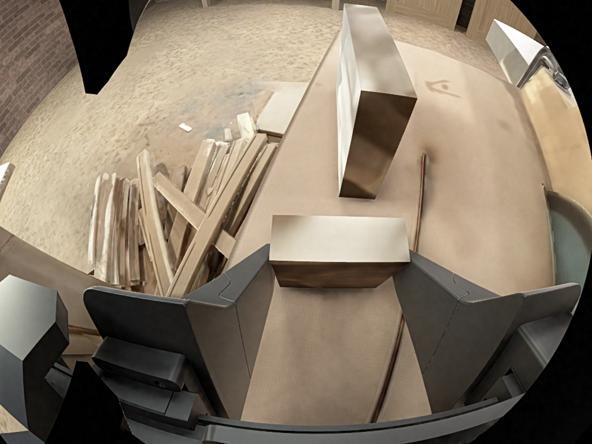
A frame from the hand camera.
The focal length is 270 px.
How distant is the rough-edged plank @ (103, 274) from the long wooden strip @ (203, 160) in centimetres?
Answer: approximately 65.8 cm
How much farther from the camera is the long wooden strip @ (203, 160) than the rough-edged plank @ (103, 274) in centimetres?
Answer: approximately 29.9 cm
From the camera's point of view, how much farther is the surface at (447, 162) than the surface at (239, 358) in centimetres?
Answer: approximately 10.5 cm
Measure how far the wooden block @ (341, 241) and the surface at (252, 124) are from each other. [centimetres]
Answer: approximately 138.4 cm
From the camera, how far is the wooden block @ (341, 241) in centimetres?
Answer: approximately 9.6 cm
depth of the surface at (357, 302)
[centimetres]
Answer: approximately 13.4 cm
